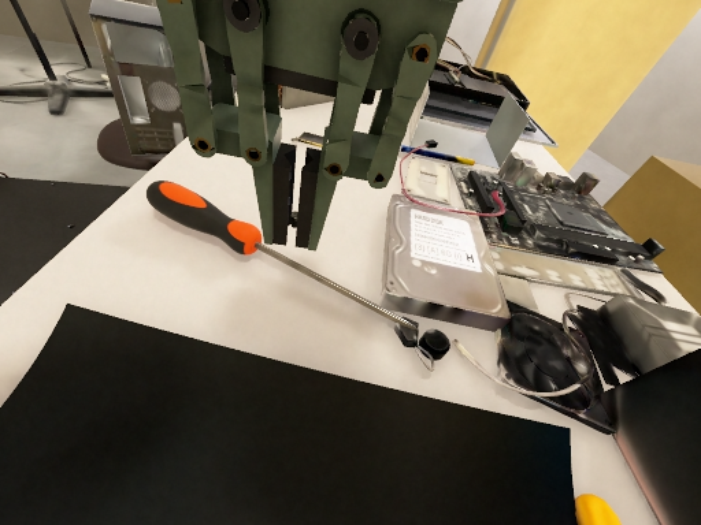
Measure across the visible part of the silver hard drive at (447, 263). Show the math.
Actual size ≈ 10.5 cm
Edge pixels: (383, 250), (498, 274)
Apparent size = √((498 − 383)² + (274 − 250)²) = 117 px
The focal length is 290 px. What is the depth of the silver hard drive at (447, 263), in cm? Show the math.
Depth = focal length × actual size ÷ apparent size = 290 × 10.5 ÷ 117 = 26.0 cm
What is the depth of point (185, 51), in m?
0.093
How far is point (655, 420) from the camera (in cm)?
17.3
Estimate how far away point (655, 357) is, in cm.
22.6
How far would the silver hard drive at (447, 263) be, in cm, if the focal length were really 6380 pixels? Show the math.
Depth = focal length × actual size ÷ apparent size = 6380 × 10.5 ÷ 117 = 572.6 cm
